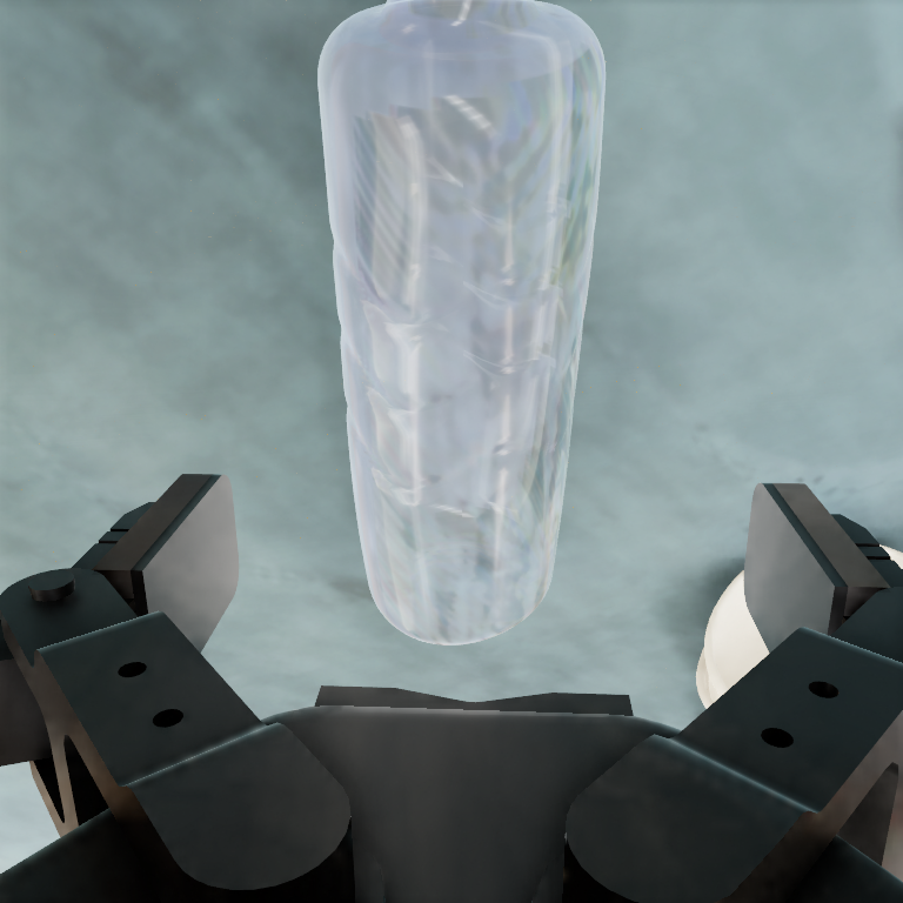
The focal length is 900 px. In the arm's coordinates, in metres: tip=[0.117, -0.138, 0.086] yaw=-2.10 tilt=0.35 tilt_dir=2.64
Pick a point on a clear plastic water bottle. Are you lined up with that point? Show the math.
Clear plastic water bottle: pixel (432, 227)
Going straight down, the gripper lands at: (491, 373)
Gap right in the image ≈ -0.011 m
Gap up in the image ≈ 0.034 m
Image right, in the arm's axes = (cos(yaw), sin(yaw)) = (cos(-2.10), sin(-2.10)) = (-0.505, -0.863)
Image up, in the arm's axes = (-sin(yaw), cos(yaw)) = (0.863, -0.505)
Move = gap right × image right + gap up × image up = -0.011 × (-0.505, -0.863) + 0.034 × (0.863, -0.505) = (0.035, -0.008) m
New position = tip + move = (0.117, -0.138) + (0.035, -0.008) = (0.152, -0.146) m
Length of the move = √(0.035² + (-0.008)²) = 0.036 m
Lined up (within 0.02 m)? 0.036 ≥ 0.02, so no
